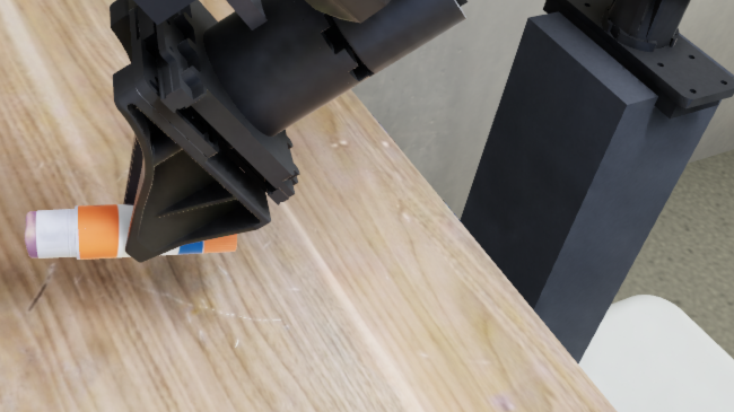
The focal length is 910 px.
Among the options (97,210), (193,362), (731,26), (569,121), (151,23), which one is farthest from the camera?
(731,26)

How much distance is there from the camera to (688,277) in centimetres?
190.6

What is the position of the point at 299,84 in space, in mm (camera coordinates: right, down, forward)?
(-29, -52, 391)

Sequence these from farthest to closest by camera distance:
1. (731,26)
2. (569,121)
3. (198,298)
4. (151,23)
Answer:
(731,26) > (569,121) > (198,298) > (151,23)

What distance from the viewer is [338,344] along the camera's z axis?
1.766ft

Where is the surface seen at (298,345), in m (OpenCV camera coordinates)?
(-0.040, 0.082, 0.533)

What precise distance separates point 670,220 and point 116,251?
176.2 cm

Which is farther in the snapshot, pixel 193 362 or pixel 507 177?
pixel 507 177

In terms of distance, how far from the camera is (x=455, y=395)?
0.526 meters

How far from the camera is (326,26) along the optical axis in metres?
0.380

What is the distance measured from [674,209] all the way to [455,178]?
615 millimetres

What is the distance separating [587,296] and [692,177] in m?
1.269

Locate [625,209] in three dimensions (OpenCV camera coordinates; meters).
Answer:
(0.259, 0.003, 0.916)

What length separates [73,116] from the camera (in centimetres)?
64.5

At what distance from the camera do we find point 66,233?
1.479 feet

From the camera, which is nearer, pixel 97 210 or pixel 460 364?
pixel 97 210

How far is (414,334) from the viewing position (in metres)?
0.554

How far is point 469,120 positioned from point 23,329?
1218mm

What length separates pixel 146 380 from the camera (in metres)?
0.498

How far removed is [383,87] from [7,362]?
1.042m

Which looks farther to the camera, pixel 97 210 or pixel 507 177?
pixel 507 177

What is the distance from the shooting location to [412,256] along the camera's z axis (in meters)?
0.601

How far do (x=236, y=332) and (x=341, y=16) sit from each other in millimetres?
239
